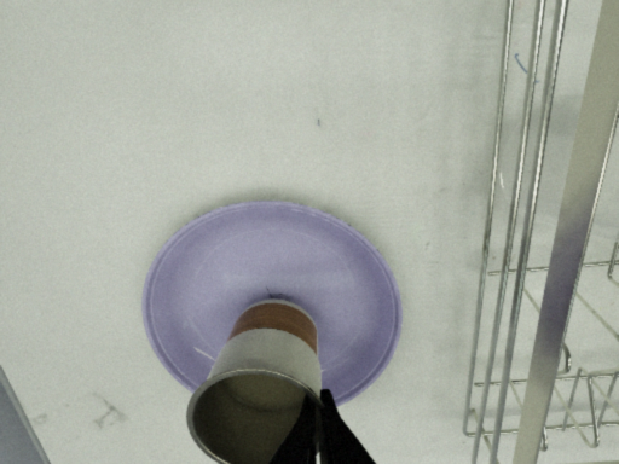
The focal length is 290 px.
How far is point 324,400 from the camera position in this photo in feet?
0.53

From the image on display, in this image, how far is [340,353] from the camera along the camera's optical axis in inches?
10.16

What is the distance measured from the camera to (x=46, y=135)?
200 mm

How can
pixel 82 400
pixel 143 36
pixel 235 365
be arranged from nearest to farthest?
pixel 235 365, pixel 143 36, pixel 82 400

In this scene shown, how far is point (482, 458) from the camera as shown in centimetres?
31.1

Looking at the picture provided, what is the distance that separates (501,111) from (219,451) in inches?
10.09

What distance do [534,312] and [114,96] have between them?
0.36m

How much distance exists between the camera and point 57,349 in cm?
26.5

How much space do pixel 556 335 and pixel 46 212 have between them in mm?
323

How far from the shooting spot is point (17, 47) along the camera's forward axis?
182 mm

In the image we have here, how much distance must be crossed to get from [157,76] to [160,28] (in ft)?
0.09

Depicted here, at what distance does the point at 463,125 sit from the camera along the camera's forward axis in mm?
195

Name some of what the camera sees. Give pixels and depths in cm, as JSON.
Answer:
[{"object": "metal wire dish rack", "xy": [557, 285], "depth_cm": 11.9}]

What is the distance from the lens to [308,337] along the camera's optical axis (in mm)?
197

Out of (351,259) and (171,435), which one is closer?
(351,259)

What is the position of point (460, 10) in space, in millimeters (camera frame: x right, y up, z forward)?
(90, 132, 173)

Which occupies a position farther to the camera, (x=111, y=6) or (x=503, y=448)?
(x=503, y=448)

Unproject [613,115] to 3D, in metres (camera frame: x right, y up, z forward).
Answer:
(0.095, 0.036, 0.091)
